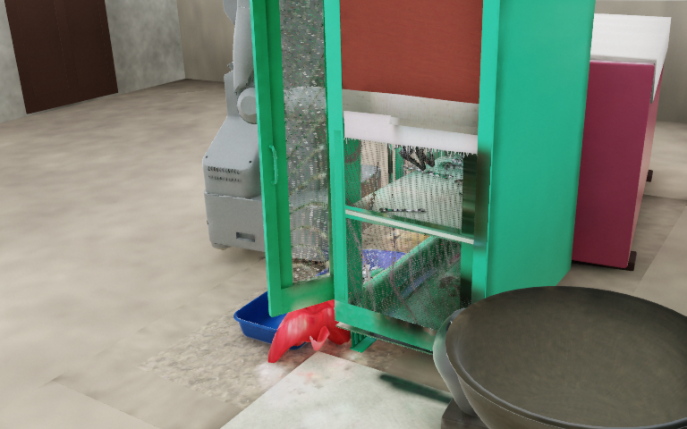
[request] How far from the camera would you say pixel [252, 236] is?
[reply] 2.55m.
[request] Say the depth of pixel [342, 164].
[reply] 1.81m.
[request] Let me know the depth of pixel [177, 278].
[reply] 2.52m.
